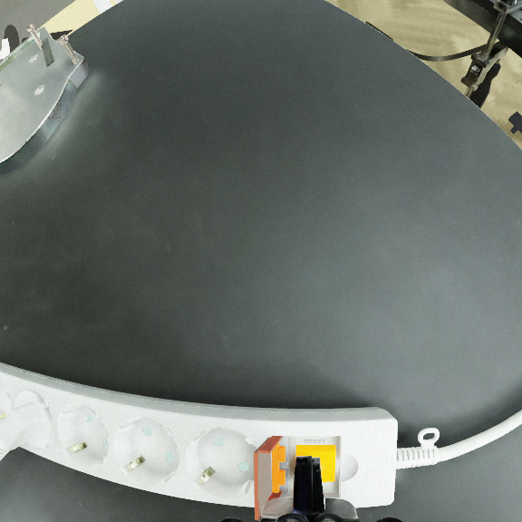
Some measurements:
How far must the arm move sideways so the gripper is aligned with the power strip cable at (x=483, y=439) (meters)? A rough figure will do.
right: 0.10 meters
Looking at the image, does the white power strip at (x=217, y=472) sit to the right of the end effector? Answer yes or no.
no
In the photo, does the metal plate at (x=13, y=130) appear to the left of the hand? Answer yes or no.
yes
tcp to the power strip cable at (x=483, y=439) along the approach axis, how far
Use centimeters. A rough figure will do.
2 centimeters
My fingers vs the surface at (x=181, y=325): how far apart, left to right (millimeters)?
left: 78 millimeters
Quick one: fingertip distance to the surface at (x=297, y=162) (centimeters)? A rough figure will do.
19 centimeters
